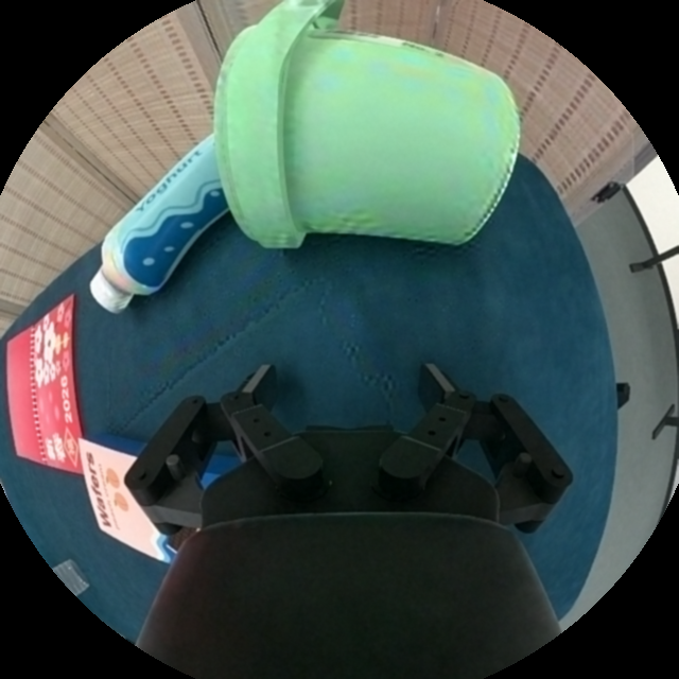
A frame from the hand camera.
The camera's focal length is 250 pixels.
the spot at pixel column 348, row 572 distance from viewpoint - 18 millimeters
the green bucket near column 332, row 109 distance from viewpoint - 65 millimeters
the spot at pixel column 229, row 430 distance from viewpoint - 100 millimeters
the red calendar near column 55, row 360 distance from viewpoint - 169 millimeters
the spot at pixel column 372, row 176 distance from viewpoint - 86 millimeters
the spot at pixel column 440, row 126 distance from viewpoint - 68 millimeters
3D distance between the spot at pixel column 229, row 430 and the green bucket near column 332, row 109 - 135 millimeters
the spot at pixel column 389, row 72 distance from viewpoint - 56 millimeters
